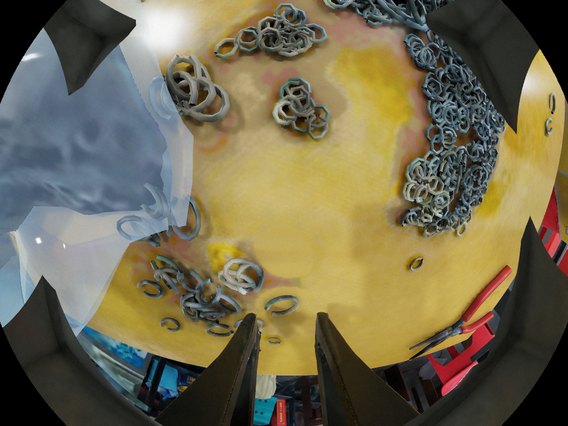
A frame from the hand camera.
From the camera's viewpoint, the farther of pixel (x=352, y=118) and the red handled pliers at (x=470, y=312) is the red handled pliers at (x=470, y=312).
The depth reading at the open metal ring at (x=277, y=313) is 104 mm.
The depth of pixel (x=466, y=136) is 67 mm.
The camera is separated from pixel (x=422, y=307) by 114 mm.
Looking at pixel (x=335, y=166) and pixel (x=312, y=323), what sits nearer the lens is pixel (x=335, y=166).
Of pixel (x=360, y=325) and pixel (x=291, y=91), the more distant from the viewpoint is pixel (x=360, y=325).
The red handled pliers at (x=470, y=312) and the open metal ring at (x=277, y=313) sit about 171 mm from each other.
